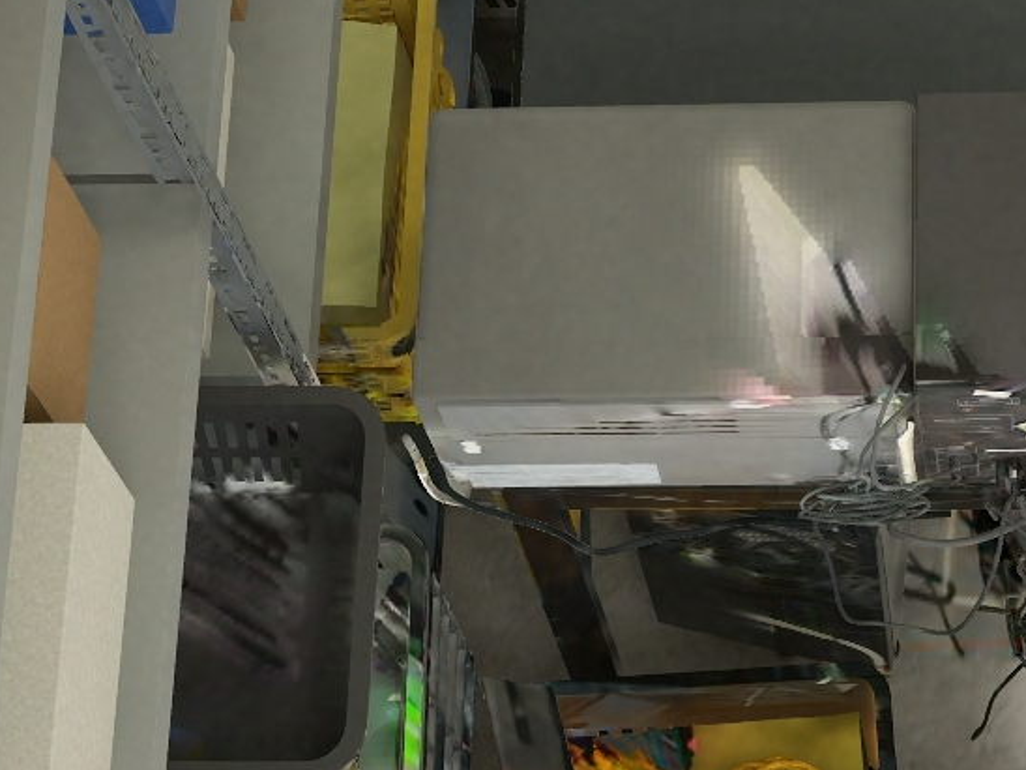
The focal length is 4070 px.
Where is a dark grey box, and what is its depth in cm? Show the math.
Location: (1004, 225)
Endpoints: (995, 92), (1001, 496)
Apparent span = sqrt((1001 - 995)^2 + (496 - 92)^2) = 404 px
Actual span: about 30.4 cm
Depth = focal length * actual span / apparent span = 4070 * 30.4 / 404 = 306.3 cm
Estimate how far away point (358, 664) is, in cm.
283.9
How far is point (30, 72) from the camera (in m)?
2.309
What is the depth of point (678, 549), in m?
3.589
